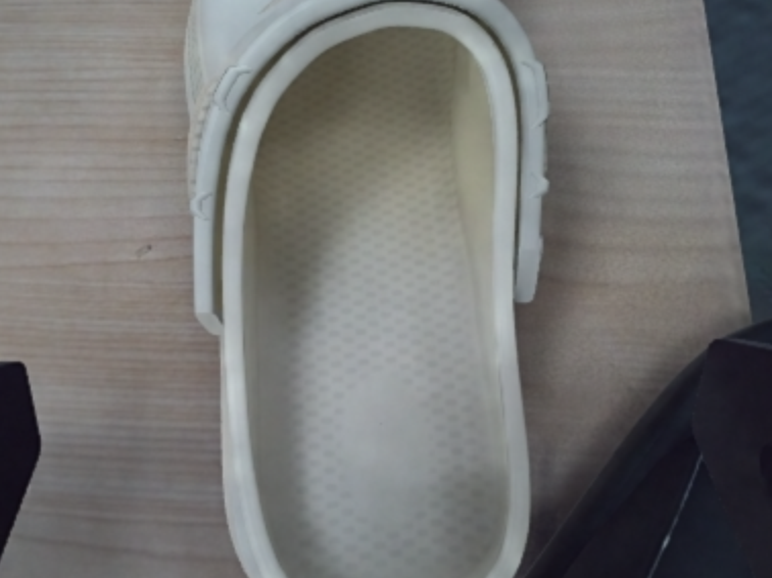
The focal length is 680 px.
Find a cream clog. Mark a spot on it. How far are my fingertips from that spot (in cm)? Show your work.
Where the fingertips would meet: at (365, 394), depth ≈ 9.1 cm
Cream clog: at (399, 170), depth ≈ 22.0 cm
Ahead = object depth - fingertip depth = 22.0 - 9.1 = 12.9 cm
Right of the fingertips ≈ 1.3 cm
Down from the fingertips ≈ -4.8 cm
Total distance = √(ahead² + right² + down²) = √(12.9² + 1.3² + (-4.8)²) = 13.8 cm
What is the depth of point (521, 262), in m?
0.172
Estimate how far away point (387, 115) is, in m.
0.228
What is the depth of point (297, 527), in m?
0.182
